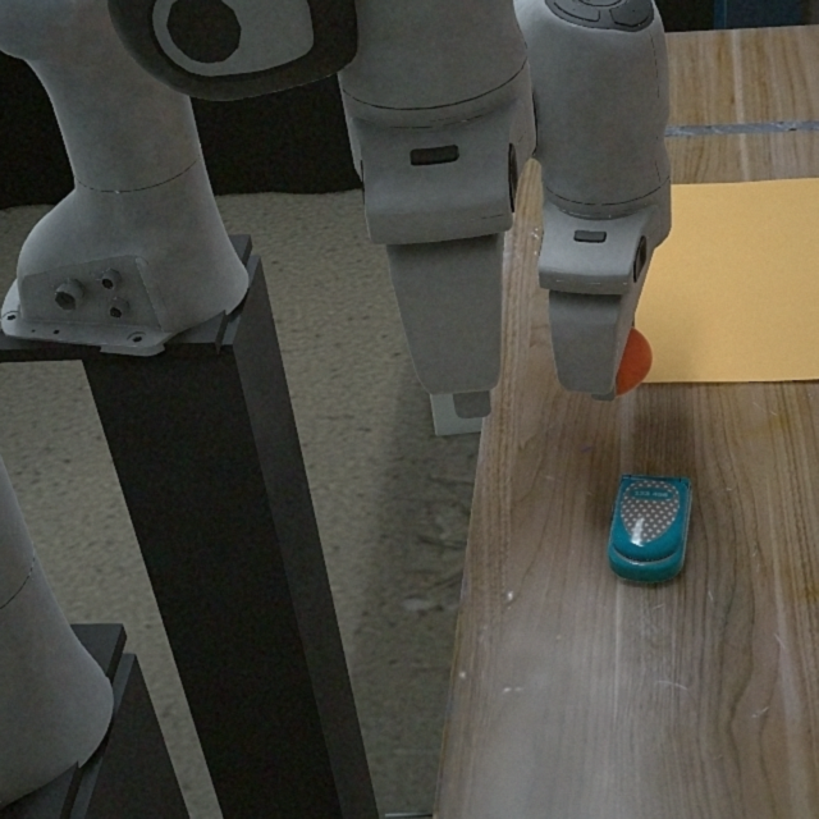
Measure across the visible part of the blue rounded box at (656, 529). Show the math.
Real size: about 5.3 cm
Opposite edges: (611, 525), (687, 532)
Apparent size = sqrt((687 - 611)^2 + (532 - 525)^2) = 76 px
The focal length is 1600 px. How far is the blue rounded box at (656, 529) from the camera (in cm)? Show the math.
Depth = focal length * real size / apparent size = 1600 * 5.3 / 76 = 111.6 cm
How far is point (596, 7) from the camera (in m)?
1.005
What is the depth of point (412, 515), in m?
2.487
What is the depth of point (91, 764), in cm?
104.5
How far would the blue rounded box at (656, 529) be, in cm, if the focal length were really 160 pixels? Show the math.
Depth = focal length * real size / apparent size = 160 * 5.3 / 76 = 11.2 cm
